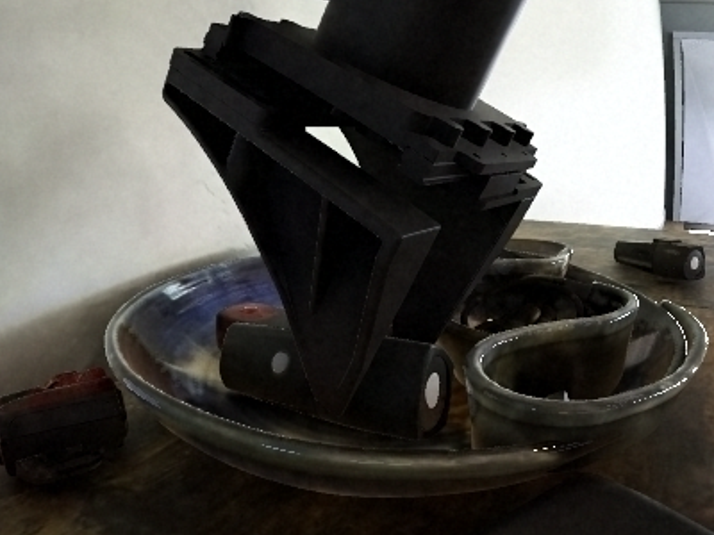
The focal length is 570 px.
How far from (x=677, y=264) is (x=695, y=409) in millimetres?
246

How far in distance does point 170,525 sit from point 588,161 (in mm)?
1484

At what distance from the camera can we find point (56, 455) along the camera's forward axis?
0.637 ft

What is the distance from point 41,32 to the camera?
24.1 cm

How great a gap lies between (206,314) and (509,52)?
711 mm

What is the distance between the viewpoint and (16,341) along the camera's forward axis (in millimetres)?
247

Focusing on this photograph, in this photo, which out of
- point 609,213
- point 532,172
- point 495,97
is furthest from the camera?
point 609,213

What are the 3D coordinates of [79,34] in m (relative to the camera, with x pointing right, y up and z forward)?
(-0.146, 0.123, 0.260)

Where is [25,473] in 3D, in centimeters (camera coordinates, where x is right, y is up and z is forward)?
(-12.8, -7.8, 18.5)

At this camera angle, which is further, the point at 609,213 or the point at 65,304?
the point at 609,213

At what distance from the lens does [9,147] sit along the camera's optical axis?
0.776 ft

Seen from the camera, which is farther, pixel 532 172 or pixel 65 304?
pixel 532 172

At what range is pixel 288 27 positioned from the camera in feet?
0.565

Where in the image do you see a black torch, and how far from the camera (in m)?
(673,252), 0.445 m

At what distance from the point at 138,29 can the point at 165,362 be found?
18.7 cm

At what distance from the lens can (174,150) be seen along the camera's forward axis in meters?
0.326

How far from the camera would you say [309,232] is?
0.170m

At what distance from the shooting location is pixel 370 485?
0.500 ft
